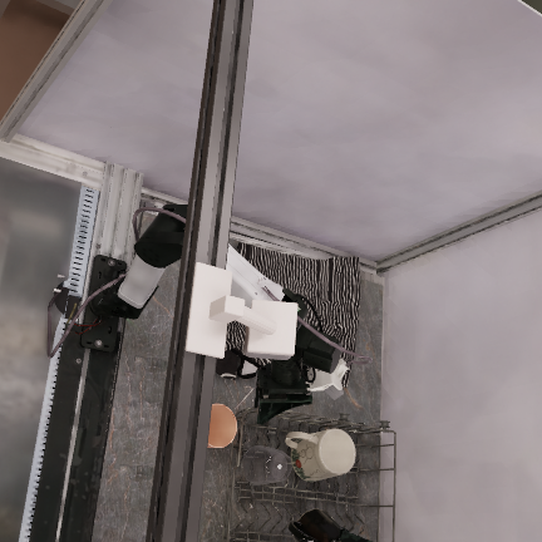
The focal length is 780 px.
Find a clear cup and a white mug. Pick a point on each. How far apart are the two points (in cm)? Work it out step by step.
Clear cup: pixel (279, 462), depth ≈ 165.5 cm
White mug: pixel (318, 456), depth ≈ 170.1 cm
Difference across the image ≈ 8.2 cm
Depth difference = 170.1 - 165.5 = 4.6 cm
Distance = √(difference across the image² + depth difference²) = √(8.2² + 4.6²) = 9.4 cm
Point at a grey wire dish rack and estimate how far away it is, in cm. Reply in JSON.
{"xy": [241, 419], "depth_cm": 169.1}
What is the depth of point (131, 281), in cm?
143.4
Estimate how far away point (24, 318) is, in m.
1.515
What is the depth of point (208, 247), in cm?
66.0
